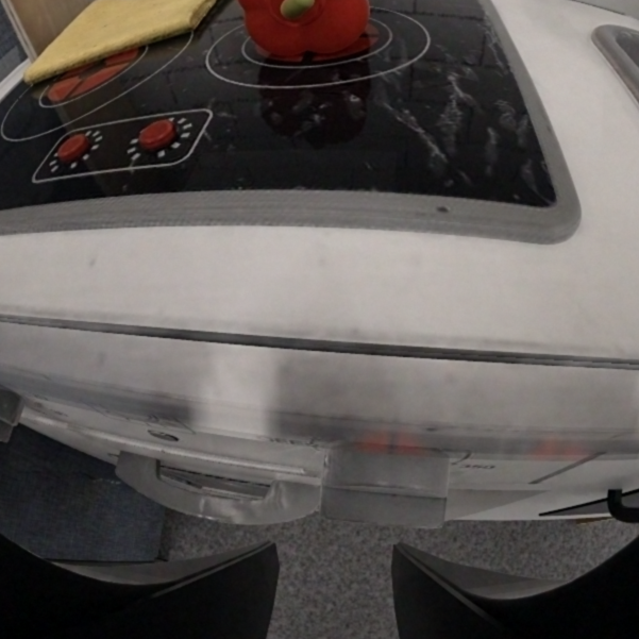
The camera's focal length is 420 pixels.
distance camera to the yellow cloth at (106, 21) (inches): 6.8
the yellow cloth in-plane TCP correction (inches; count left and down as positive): (5.6, -8.1)
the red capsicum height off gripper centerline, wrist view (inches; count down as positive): -6.1
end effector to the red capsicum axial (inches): 2.5
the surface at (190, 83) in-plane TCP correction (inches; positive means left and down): (2.1, -5.3)
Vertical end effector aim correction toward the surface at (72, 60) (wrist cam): up
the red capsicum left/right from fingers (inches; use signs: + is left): 0.3
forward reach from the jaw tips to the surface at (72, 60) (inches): 4.5
